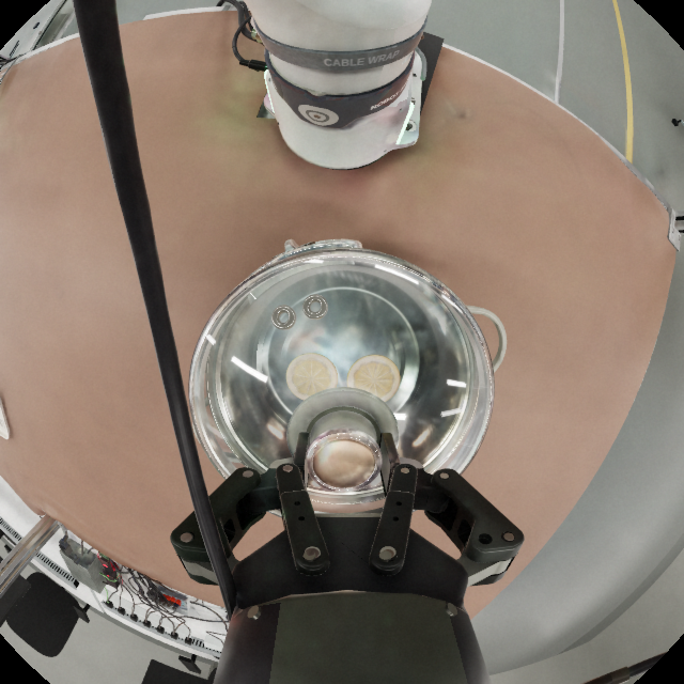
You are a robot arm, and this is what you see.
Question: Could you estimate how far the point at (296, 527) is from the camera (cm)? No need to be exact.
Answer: 10 cm

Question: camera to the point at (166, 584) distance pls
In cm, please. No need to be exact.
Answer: 52 cm

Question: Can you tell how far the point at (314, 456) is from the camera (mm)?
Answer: 166 mm

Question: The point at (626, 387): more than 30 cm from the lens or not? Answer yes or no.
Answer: yes

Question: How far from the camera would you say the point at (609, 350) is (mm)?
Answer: 379 mm

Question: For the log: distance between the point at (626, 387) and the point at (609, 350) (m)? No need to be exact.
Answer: 0.11 m

